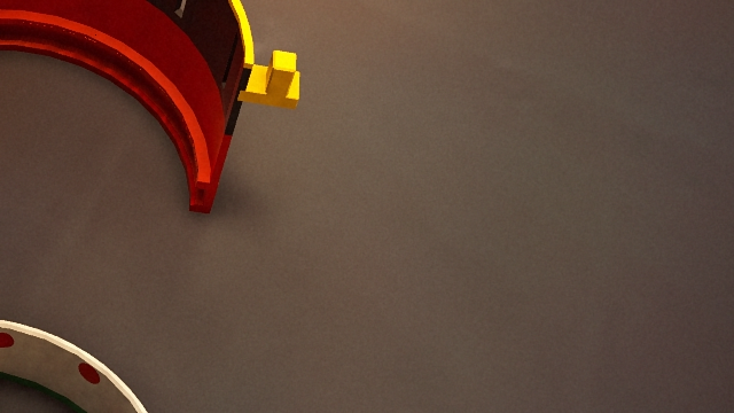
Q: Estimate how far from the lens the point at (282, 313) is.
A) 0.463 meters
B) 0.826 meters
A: B
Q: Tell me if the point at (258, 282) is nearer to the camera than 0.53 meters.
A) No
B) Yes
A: A
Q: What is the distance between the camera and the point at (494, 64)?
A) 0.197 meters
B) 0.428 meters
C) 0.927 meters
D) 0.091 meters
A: C
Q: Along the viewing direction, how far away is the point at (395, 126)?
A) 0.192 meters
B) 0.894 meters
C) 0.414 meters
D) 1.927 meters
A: B
